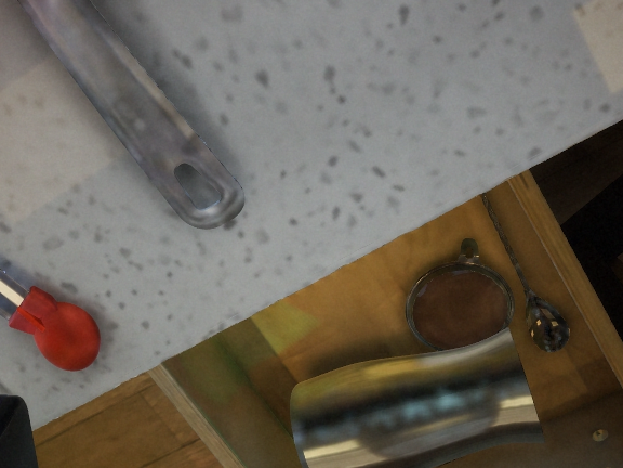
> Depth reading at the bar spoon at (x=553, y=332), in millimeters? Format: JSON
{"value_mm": 540}
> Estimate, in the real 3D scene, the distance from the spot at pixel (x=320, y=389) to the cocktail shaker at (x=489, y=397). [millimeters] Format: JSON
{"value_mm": 114}
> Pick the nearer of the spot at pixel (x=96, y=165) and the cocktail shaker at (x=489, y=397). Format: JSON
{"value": "spot at pixel (x=96, y=165)"}
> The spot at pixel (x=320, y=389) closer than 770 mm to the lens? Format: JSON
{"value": true}
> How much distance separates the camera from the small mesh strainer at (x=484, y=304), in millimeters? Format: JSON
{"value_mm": 521}
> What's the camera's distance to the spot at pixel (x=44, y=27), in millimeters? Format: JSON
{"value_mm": 166}
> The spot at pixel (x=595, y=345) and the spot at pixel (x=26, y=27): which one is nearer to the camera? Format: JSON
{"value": "spot at pixel (x=26, y=27)"}
